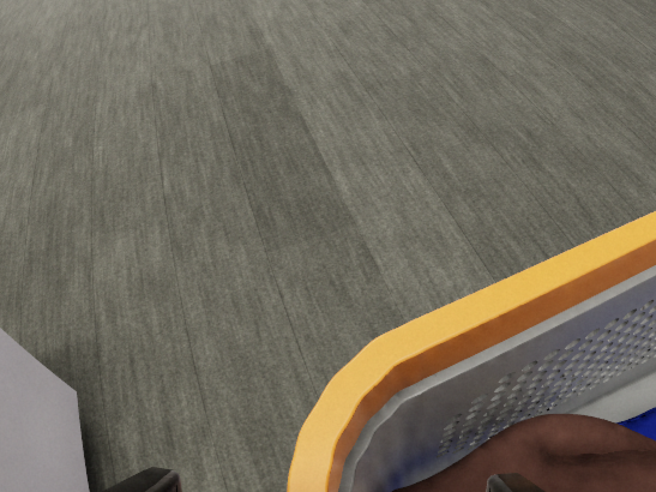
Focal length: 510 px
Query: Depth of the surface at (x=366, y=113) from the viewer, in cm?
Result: About 165 cm
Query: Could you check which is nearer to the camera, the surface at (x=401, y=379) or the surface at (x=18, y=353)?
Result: The surface at (x=401, y=379)
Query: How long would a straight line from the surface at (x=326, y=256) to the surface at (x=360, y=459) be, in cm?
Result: About 118 cm
